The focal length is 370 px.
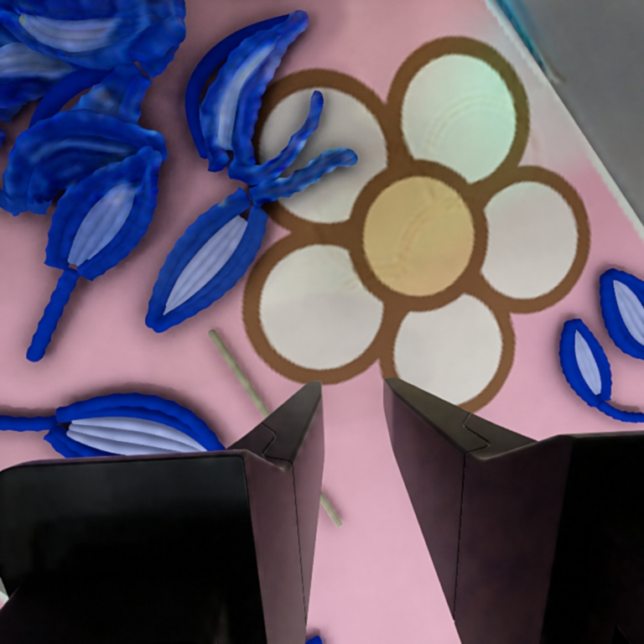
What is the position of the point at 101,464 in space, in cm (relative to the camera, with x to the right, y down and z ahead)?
(-2.2, 1.4, 3.7)

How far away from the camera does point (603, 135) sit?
0.666ft

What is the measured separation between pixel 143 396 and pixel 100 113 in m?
0.109

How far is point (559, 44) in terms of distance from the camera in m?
0.195

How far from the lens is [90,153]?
0.134 meters

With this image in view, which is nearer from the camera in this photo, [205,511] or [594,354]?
[205,511]

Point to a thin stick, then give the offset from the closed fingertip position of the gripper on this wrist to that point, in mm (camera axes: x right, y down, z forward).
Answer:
[242, 381], offset (-45, 4, 53)

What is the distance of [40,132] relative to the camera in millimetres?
125

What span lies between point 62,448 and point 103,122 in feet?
0.419

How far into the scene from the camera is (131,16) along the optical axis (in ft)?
0.381

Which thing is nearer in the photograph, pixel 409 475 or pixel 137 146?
pixel 409 475

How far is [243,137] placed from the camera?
0.497 feet

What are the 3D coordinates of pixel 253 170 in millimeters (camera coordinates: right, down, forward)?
(-29, -64, 154)

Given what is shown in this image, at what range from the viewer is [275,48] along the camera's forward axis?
150mm

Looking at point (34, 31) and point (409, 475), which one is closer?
point (409, 475)

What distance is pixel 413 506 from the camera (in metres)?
0.087

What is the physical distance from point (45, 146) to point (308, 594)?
159mm

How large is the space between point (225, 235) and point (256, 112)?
0.169 feet

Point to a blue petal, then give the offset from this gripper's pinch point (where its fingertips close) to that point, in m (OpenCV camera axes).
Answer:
(90, 232), offset (-0.098, -0.057, 0.028)
